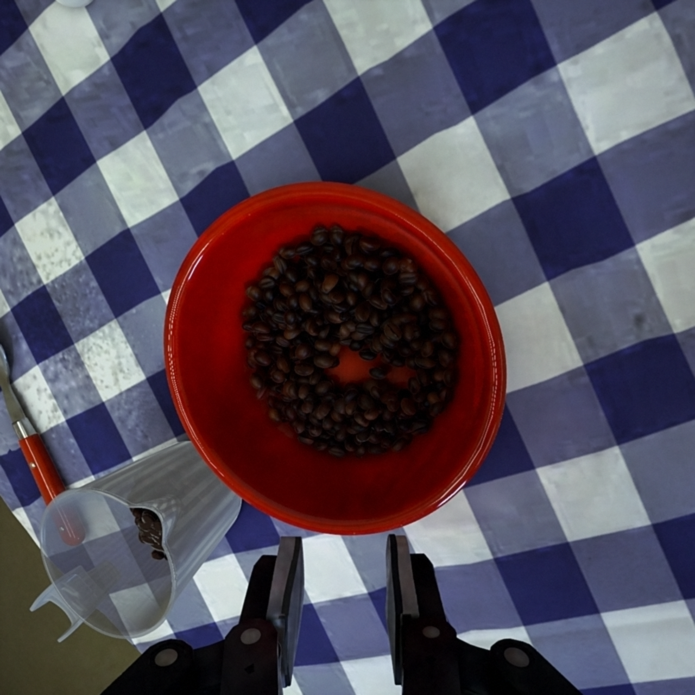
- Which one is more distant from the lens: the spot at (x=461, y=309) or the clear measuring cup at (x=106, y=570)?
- The clear measuring cup at (x=106, y=570) lies farther out.
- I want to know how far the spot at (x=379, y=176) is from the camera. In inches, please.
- The spot at (x=379, y=176) sits about 10.0 inches away.
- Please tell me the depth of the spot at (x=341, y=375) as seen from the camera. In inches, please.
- Maybe 10.9 inches.
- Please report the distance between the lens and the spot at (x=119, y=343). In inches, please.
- 12.9 inches or so.
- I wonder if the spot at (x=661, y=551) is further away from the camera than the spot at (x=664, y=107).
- Yes
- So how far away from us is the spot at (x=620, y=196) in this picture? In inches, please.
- 8.8 inches or so.
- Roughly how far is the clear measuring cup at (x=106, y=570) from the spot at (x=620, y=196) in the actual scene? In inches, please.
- Approximately 13.1 inches.
